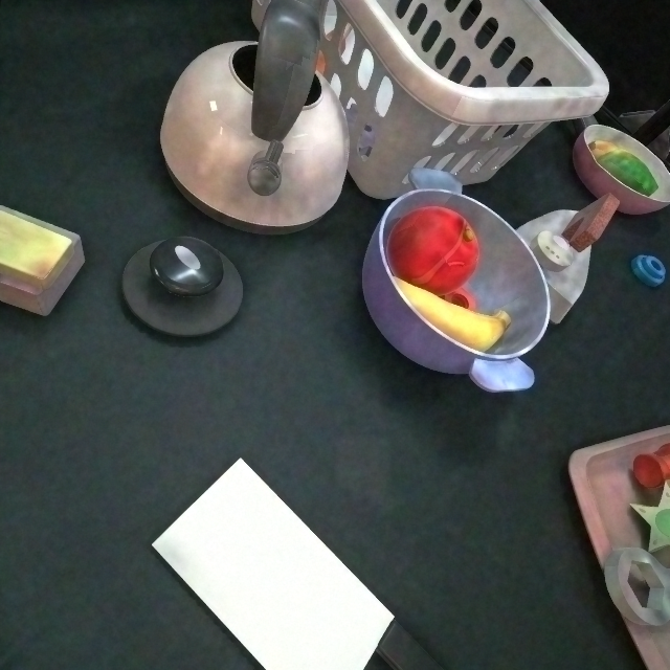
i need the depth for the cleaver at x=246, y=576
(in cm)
18.9cm.
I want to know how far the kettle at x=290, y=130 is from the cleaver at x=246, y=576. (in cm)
22.4cm.
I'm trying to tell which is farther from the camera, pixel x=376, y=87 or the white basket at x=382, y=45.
Pixel x=376, y=87.
